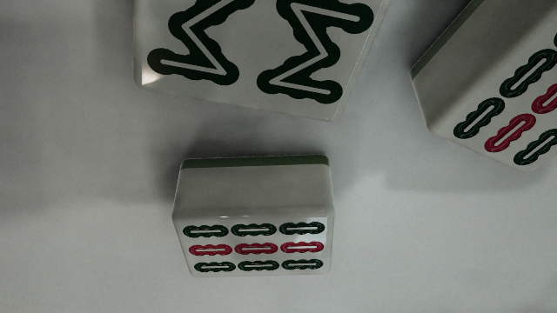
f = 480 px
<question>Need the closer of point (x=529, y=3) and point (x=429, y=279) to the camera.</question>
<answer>Point (x=529, y=3)</answer>
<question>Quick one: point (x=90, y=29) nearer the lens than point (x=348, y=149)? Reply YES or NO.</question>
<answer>YES</answer>
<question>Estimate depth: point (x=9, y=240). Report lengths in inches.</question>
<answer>6.8 inches</answer>
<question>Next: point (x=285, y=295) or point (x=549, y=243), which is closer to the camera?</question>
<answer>Point (x=549, y=243)</answer>
